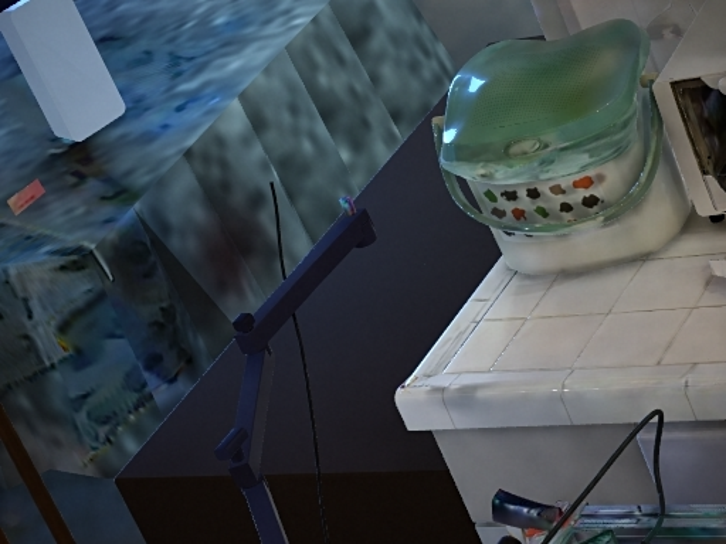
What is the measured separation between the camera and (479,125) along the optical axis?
9.388ft

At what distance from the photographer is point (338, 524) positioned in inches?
128.34

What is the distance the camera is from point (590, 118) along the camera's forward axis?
109.62 inches

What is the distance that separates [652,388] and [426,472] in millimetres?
556

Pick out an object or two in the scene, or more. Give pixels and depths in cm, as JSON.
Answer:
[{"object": "green curved lid", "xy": [577, 139], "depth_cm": 279.0}]

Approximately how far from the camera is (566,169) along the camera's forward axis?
9.245ft

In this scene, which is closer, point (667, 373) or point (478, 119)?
point (667, 373)

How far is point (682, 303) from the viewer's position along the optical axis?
2.762m

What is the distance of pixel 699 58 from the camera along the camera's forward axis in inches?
110.61

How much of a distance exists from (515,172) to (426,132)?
124.3 centimetres

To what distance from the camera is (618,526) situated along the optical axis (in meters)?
2.467

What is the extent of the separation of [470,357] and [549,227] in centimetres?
17.7

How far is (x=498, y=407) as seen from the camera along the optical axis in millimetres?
2762

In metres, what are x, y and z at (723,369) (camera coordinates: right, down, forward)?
(0.382, 0.103, 2.603)

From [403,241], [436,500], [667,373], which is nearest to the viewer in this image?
[667,373]

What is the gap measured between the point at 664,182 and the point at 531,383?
0.321m

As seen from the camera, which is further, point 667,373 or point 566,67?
point 566,67

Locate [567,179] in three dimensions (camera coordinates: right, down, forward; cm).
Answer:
(23.6, -10.7, 283.7)
